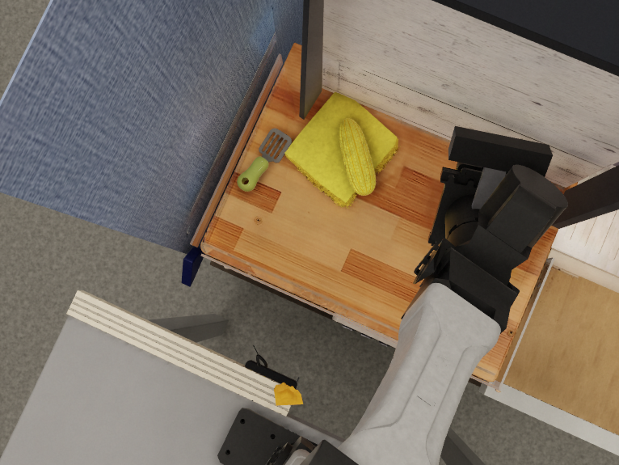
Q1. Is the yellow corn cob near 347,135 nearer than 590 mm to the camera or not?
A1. No

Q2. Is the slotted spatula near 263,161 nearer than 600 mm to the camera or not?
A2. No

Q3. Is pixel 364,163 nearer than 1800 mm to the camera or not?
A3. Yes

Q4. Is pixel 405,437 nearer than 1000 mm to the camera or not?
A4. Yes

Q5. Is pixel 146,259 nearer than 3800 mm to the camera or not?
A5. Yes

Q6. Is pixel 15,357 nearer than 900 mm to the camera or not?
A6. No

